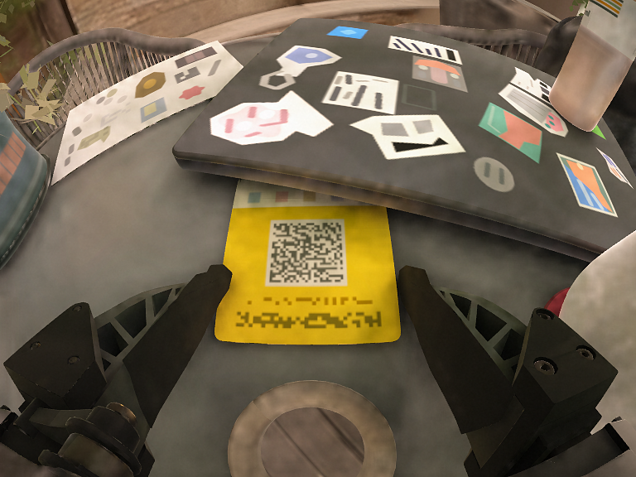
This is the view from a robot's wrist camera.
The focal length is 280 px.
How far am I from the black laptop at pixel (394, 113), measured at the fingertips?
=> About 10.5 centimeters from the black laptop at pixel (394, 113).
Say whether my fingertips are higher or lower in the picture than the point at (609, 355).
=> The fingertips are higher in the picture.
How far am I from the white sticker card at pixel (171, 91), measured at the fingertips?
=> About 23.0 centimeters from the white sticker card at pixel (171, 91).
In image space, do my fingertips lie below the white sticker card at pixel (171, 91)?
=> Yes.
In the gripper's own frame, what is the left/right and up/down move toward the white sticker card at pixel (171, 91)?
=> The alignment correction needed for the white sticker card at pixel (171, 91) in the gripper frame is 13.5 centimeters left and 12.1 centimeters up.
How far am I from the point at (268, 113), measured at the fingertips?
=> About 9.7 centimeters from the point at (268, 113).
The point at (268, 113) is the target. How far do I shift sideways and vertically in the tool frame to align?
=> In the gripper's frame, pointing the fingers straight at the point at (268, 113) calls for a shift of 2.3 centimeters left and 7.7 centimeters up.
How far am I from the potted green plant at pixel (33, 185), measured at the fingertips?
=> About 24.2 centimeters from the potted green plant at pixel (33, 185).
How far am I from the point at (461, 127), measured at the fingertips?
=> About 12.3 centimeters from the point at (461, 127).
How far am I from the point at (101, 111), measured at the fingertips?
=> About 29.1 centimeters from the point at (101, 111).
